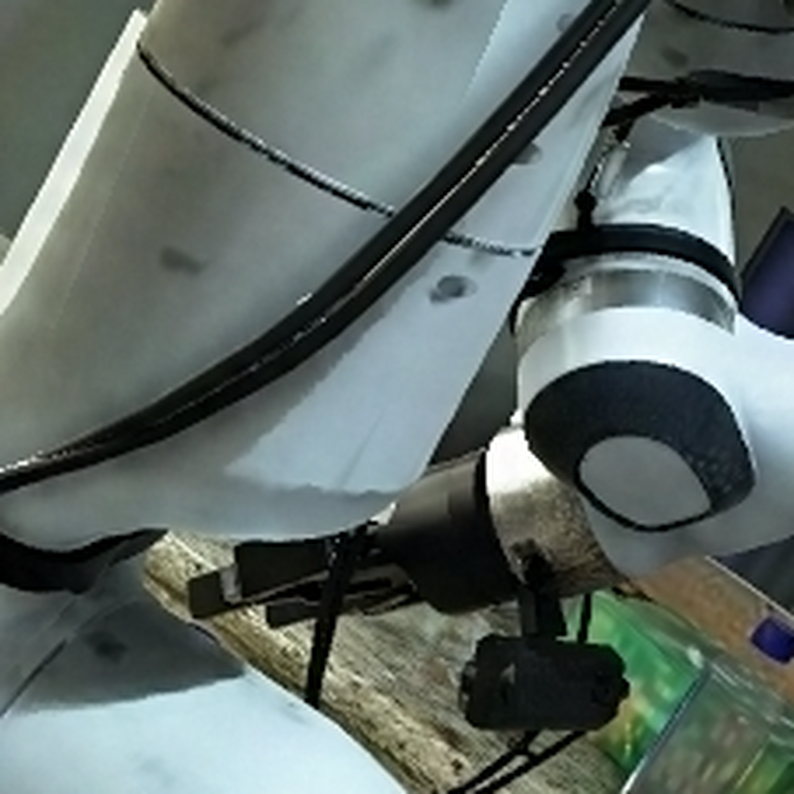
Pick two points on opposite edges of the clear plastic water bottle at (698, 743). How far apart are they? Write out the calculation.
Physical size ≈ 5.9 cm
Edge pixels: (668, 723), (742, 772)
Size in the image = √((742 - 668)² + (772 - 723)²) = 89 px
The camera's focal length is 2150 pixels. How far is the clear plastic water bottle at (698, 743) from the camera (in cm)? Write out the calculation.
Distance = focal length · physical size / size in the image = 2150 · 5.9 / 89 = 142.5 cm
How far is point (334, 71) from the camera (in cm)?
46.6
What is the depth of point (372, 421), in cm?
51.0
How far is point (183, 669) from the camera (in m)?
0.569
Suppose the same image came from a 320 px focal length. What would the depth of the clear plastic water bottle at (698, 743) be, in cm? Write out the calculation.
Distance = focal length · physical size / size in the image = 320 · 5.9 / 89 = 21.2 cm
